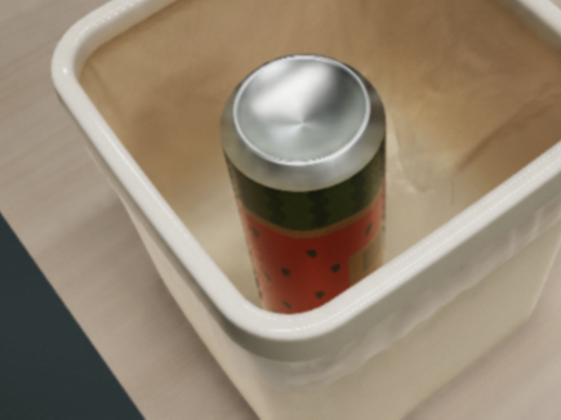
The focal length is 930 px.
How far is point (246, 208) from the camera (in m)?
0.324
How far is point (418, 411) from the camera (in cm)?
40.1
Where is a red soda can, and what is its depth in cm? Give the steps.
Pixel: (328, 115)
Endpoints: (234, 199), (385, 161)
Apparent size = sqrt((385 - 234)^2 + (199 - 161)^2) = 156 px
Real size: about 5.5 cm
Distance from the camera = focal length * real size / apparent size = 930 * 5.5 / 156 = 32.8 cm
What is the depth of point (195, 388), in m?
0.414
